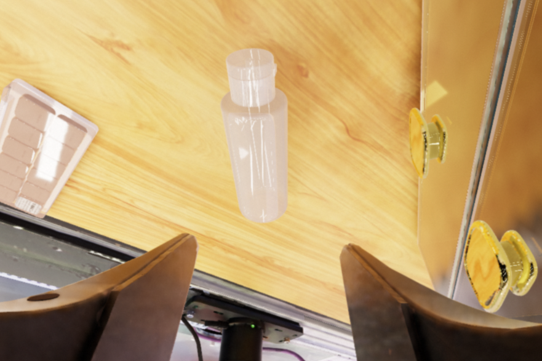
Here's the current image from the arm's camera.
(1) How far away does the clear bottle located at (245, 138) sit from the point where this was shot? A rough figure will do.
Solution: I'd say 17 cm.
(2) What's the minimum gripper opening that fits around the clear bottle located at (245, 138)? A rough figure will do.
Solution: Somewhere near 4 cm.
